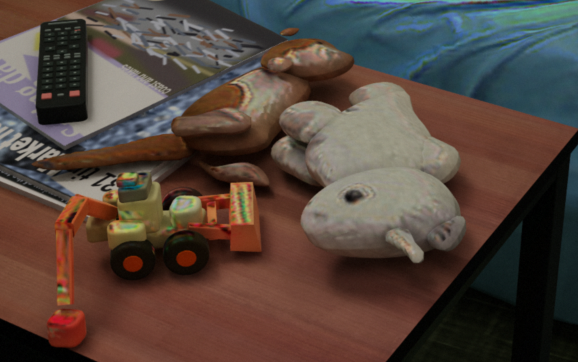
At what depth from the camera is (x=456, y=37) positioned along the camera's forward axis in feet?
4.452

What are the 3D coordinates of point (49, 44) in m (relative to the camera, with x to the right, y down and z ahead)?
(-0.222, -0.127, 1.217)

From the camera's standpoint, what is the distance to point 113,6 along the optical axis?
1316mm

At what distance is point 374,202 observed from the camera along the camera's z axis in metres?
0.933

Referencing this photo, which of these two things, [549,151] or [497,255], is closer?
[549,151]

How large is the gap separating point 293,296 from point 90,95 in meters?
0.324

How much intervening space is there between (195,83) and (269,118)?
0.113 metres

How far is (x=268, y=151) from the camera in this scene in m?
1.120

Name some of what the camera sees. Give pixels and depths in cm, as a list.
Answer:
- toy excavator (143, 226): 96.4 cm
- magazine (200, 35): 126.0 cm
- white plush unicorn (379, 187): 94.3 cm
- black remote control (57, 41): 122.1 cm

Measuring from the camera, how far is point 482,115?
115.7 cm

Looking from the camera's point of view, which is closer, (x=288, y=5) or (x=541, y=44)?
(x=541, y=44)

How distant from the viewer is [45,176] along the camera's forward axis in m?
1.076

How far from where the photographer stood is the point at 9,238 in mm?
1029

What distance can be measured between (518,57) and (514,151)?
0.795 feet

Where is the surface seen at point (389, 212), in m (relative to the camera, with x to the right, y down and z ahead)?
(0.072, 0.023, 0.933)

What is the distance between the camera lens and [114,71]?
1.207m

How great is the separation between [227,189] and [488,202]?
213 millimetres
